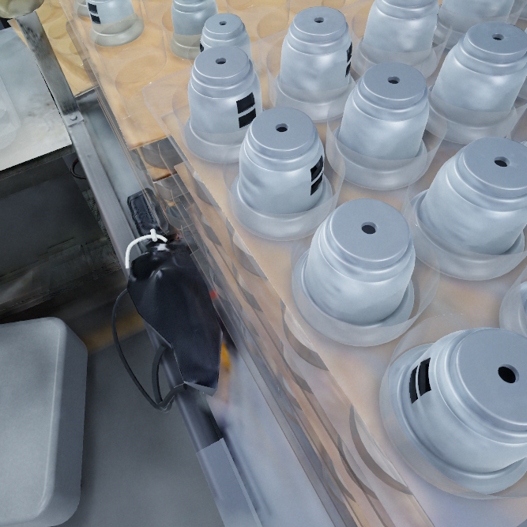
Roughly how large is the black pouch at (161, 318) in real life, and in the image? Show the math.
Real size ≈ 22.0 cm
Endpoints: (140, 255), (186, 388)
Apparent size = sqrt((186 - 140)^2 + (388 - 255)^2) = 141 px
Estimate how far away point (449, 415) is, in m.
0.232
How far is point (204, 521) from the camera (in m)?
1.211
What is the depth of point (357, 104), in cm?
37.1
